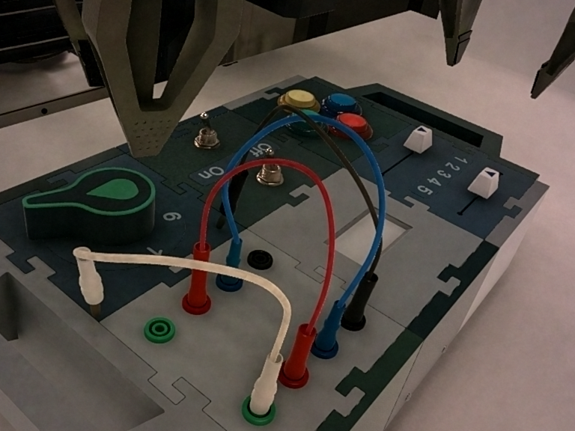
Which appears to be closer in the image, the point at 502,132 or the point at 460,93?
the point at 502,132

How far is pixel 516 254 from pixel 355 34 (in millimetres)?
496

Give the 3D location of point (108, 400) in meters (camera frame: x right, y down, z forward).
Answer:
(-0.078, 0.081, 0.251)

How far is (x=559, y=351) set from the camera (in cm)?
40.1

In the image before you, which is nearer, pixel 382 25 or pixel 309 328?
pixel 309 328

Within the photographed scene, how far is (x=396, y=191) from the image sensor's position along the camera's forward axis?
377mm

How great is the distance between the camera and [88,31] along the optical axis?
0.190m

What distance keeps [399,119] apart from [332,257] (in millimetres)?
279

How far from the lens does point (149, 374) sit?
0.233 metres

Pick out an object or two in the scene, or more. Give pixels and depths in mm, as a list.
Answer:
- red plug [292,366]: 236 mm
- black plug [353,314]: 269 mm
- white plug [268,387]: 213 mm

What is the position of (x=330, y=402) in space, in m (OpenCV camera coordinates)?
(0.017, 0.076, 0.238)

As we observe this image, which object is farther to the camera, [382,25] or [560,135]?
[382,25]

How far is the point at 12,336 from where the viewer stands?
286mm

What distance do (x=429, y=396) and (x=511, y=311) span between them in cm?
11.3

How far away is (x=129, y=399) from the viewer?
0.781 feet

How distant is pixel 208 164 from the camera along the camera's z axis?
1.202ft

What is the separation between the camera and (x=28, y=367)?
22.6 centimetres

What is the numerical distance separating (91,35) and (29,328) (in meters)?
0.157
